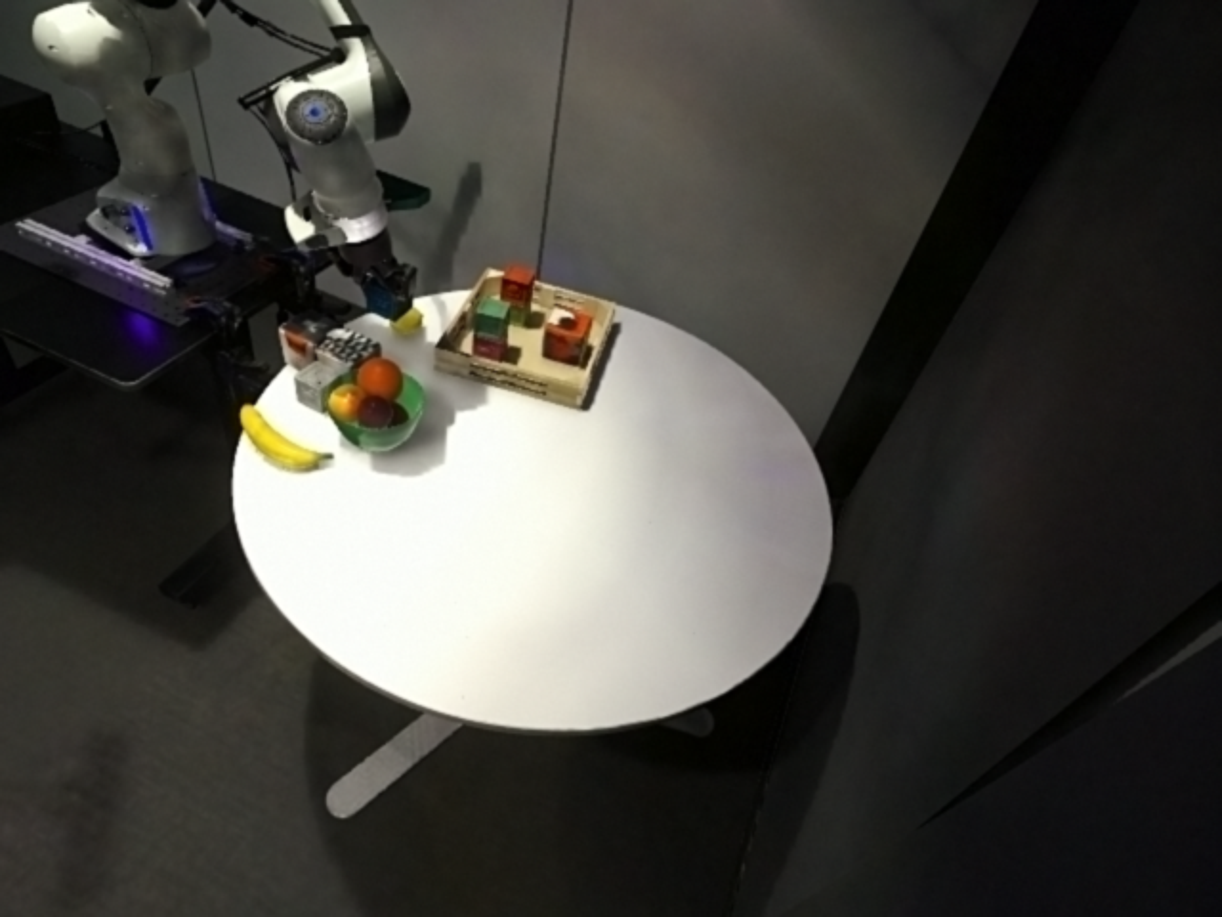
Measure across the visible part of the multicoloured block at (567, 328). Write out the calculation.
Physical size ≈ 10.5 cm
Opposite edges: (559, 362), (572, 309)
Apparent size = sqrt((572 - 559)^2 + (362 - 309)^2) = 55 px
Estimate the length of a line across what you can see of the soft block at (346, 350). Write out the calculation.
Physical size ≈ 8.6 cm
Opposite edges: (324, 363), (370, 338)
Apparent size = sqrt((370 - 324)^2 + (363 - 338)^2) = 52 px
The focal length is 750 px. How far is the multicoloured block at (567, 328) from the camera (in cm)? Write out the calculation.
Depth = focal length * physical size / apparent size = 750 * 10.5 / 55 = 143.2 cm
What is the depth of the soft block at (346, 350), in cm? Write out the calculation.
Depth = focal length * physical size / apparent size = 750 * 8.6 / 52 = 124.0 cm
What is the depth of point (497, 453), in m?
1.267
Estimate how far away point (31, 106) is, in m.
1.597
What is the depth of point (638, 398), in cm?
143.8
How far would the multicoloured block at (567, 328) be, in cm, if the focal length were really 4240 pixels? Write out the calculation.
Depth = focal length * physical size / apparent size = 4240 * 10.5 / 55 = 809.5 cm
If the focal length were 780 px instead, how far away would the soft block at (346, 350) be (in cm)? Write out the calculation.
Depth = focal length * physical size / apparent size = 780 * 8.6 / 52 = 129.0 cm
